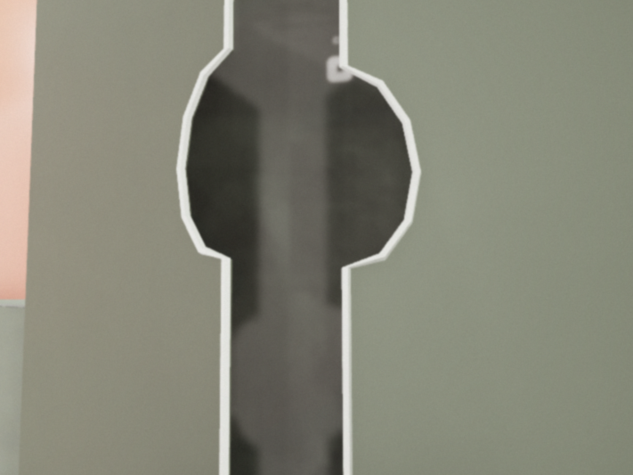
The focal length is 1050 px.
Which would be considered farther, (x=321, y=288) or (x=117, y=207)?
(x=321, y=288)

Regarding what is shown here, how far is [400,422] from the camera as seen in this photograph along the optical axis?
119 mm

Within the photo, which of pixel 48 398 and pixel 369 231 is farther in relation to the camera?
pixel 369 231

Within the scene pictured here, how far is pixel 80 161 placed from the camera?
14.2cm

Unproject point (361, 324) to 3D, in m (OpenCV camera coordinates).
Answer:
(0.005, 0.010, 0.120)

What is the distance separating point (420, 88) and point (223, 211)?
0.081m

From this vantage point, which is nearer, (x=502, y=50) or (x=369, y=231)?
(x=502, y=50)

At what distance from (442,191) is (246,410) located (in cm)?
8.2

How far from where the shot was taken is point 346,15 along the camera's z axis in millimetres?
126

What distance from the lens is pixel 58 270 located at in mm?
143

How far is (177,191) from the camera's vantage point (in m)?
0.123

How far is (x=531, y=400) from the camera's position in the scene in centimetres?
12.5

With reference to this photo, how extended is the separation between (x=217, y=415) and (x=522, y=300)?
0.040 m

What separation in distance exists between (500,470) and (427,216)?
0.100 ft

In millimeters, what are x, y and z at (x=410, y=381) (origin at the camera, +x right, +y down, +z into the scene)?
(11, 16, 120)

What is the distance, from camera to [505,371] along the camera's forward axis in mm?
125

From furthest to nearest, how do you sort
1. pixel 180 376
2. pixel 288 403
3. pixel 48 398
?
1. pixel 288 403
2. pixel 48 398
3. pixel 180 376

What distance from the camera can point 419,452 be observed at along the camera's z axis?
119mm

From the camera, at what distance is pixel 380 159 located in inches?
7.84

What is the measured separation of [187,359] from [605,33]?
68mm

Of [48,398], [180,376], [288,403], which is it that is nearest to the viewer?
[180,376]

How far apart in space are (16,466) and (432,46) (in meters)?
0.114

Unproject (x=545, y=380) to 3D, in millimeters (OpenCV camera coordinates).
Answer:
(27, 17, 126)
